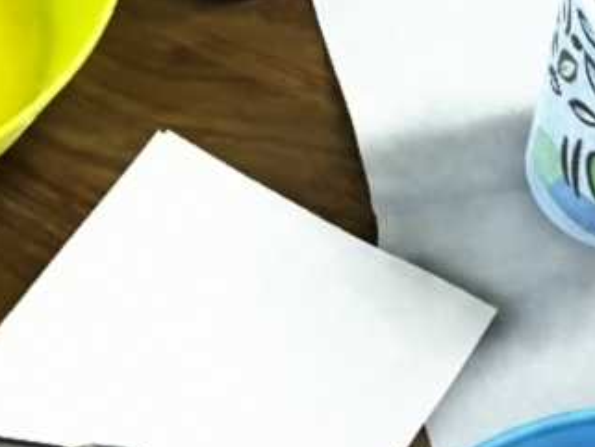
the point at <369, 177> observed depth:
43 cm.
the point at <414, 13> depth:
46 cm.
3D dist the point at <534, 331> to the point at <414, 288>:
4 cm.
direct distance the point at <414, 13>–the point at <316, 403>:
15 cm.
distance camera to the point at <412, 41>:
46 cm.
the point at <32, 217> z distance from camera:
42 cm.
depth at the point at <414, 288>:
41 cm.
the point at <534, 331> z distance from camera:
41 cm.
